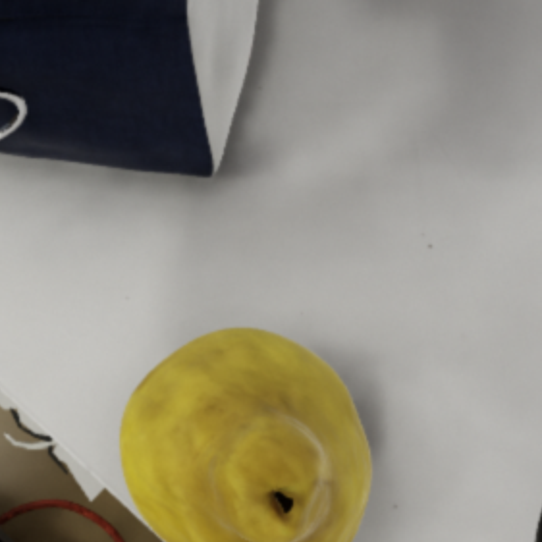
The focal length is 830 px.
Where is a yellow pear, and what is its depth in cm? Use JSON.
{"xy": [286, 436], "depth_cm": 18.5}
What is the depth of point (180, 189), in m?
0.283
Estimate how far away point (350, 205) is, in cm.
28.4
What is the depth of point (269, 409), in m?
0.199
